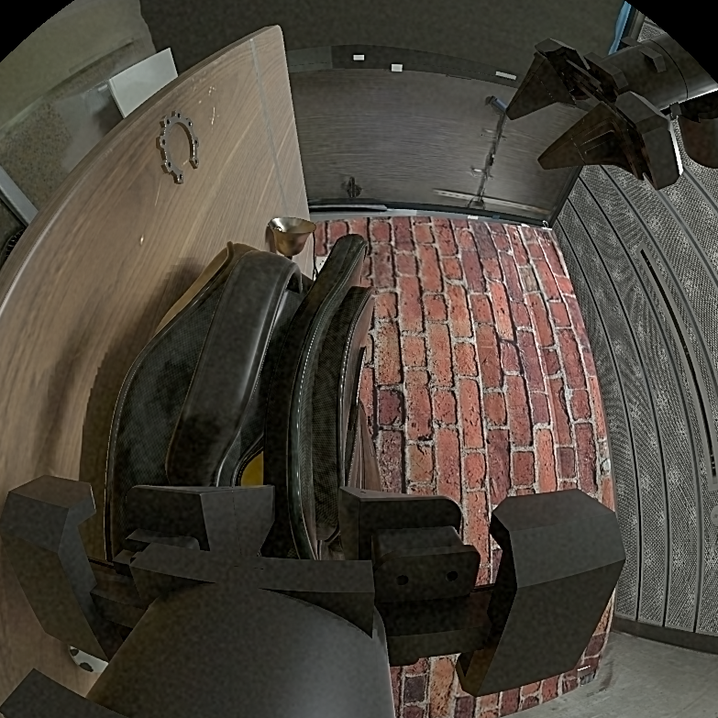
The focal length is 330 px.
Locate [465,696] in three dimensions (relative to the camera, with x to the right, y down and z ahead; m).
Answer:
(0.291, 0.852, 0.510)

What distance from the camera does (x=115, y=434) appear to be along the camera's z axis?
0.414ft

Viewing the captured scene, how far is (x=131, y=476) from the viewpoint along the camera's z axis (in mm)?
120

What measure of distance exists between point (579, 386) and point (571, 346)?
5.03 inches

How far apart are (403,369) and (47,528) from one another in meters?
0.824

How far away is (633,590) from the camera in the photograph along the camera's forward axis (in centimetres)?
97.6

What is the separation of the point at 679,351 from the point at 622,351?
0.422 metres

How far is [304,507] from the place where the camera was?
141 mm

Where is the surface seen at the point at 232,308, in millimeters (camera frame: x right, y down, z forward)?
(-45, -19, 114)

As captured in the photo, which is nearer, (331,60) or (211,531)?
(211,531)

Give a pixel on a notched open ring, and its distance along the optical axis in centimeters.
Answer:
[164,136], 17.6 centimeters

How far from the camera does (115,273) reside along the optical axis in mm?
156

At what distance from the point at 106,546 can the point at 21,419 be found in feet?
0.228

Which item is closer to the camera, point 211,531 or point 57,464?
point 211,531

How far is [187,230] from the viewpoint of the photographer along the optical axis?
0.781ft

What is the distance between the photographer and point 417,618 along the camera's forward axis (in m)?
0.063

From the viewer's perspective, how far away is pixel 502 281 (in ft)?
3.257

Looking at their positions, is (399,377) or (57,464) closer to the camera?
(57,464)

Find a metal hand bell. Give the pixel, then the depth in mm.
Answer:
(294,234), 458 mm
